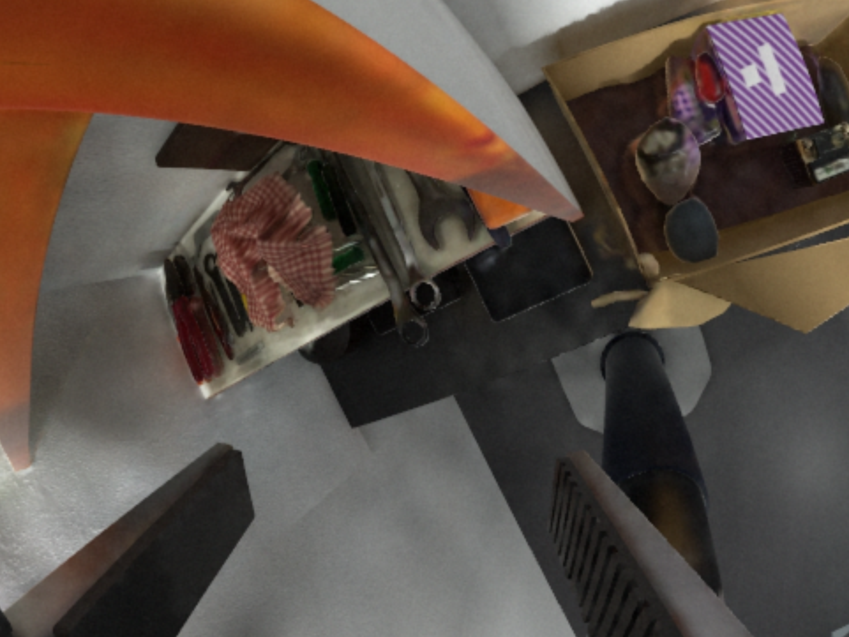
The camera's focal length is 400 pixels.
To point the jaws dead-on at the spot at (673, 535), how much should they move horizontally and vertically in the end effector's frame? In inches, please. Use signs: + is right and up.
[11.0, -9.6]
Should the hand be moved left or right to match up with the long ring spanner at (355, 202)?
left
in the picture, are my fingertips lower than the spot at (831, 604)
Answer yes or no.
no
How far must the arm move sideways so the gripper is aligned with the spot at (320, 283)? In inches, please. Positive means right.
-5.0
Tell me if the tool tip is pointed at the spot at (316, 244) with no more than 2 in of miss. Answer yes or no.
no
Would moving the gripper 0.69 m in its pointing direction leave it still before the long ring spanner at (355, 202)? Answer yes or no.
no
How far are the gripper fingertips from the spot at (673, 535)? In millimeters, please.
431
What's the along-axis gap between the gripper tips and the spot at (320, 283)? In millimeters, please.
368
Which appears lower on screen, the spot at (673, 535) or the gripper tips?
the spot at (673, 535)
